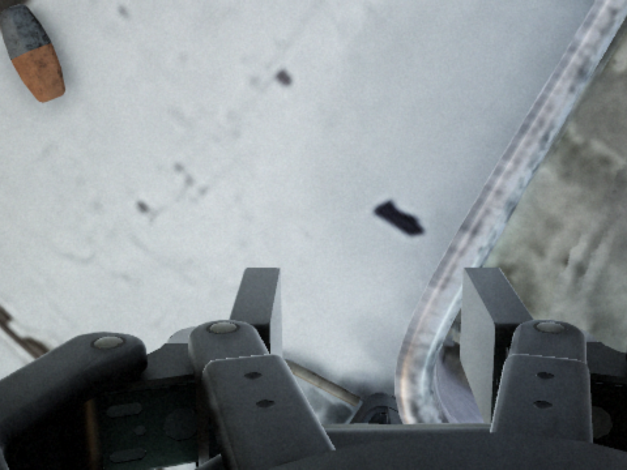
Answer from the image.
Q: From this vantage point, how far off is the two-tone tapered cylinder seen at column 30, row 62?
A) 29.3 centimetres B) 52.9 centimetres
A: A) 29.3 centimetres
Q: Is the spot at column 48, row 320 nearer to the camera than the spot at column 606, row 400, or the other way round?
A) the spot at column 48, row 320 B) the spot at column 606, row 400
A: B) the spot at column 606, row 400
Q: Please determine how far apart the two-tone tapered cylinder seen at column 30, row 62 and the spot at column 231, row 377 are.
A) 21.6 centimetres B) 3.5 centimetres C) 6.4 centimetres D) 11.8 centimetres
A: A) 21.6 centimetres
Q: The spot at column 489, row 51 is how far from the camera?
A) 51.9 centimetres B) 29.6 centimetres
A: B) 29.6 centimetres
Q: how far away is the spot at column 173, row 68 from the camera in this shot
A) 30.0 centimetres B) 62.4 centimetres
A: A) 30.0 centimetres
